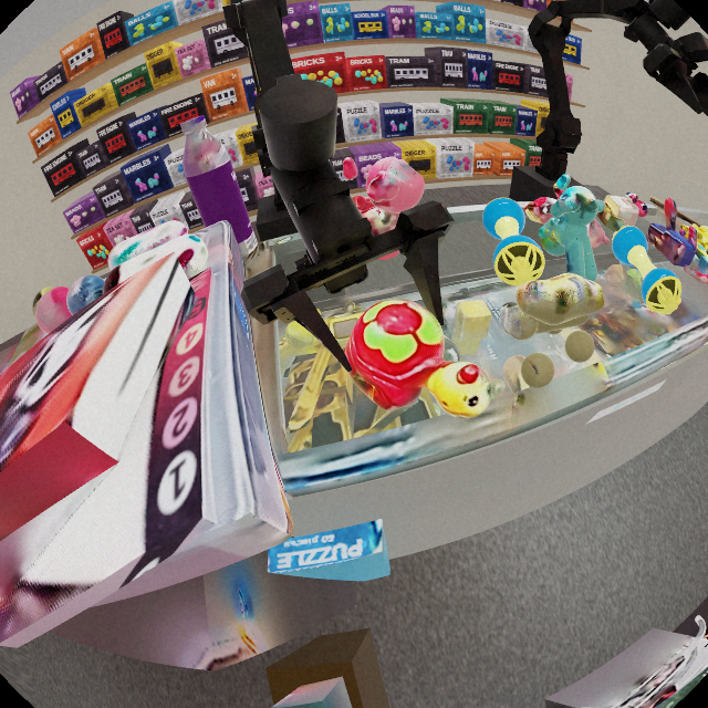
> Camera distance of the flat box at (74, 563)?
Somewhere near 4.2 in.
> i need the depth for the red box at (56, 406)
About 4.6 in from the camera.
> the camera and the blue puzzle box at (353, 553) less than 6 in apart? Yes or no?
No.
